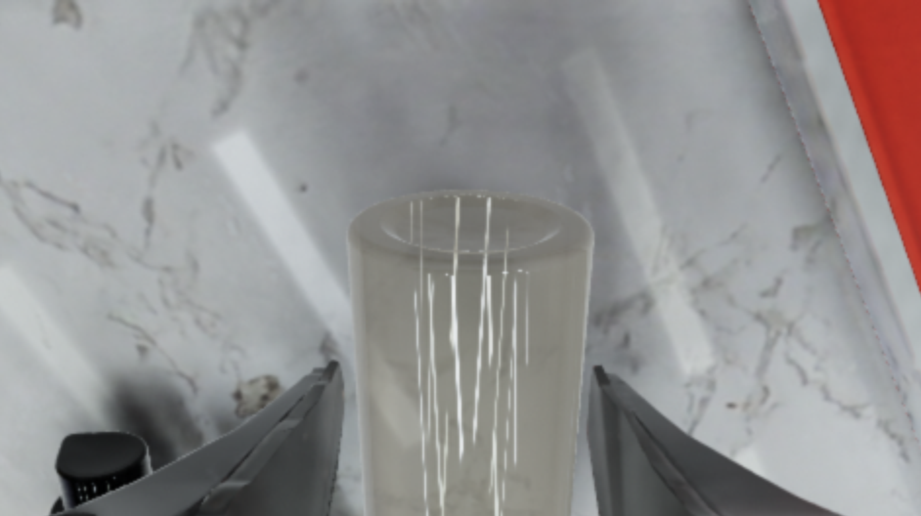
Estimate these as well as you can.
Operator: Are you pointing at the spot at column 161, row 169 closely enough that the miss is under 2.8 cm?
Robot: no
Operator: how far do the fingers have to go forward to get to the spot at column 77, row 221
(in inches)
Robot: approximately 0.9 in
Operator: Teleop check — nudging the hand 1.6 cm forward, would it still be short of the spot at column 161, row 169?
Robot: yes
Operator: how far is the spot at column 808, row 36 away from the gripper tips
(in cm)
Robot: approximately 8.3 cm
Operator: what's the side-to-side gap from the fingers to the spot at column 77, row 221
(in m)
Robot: left: 0.078 m
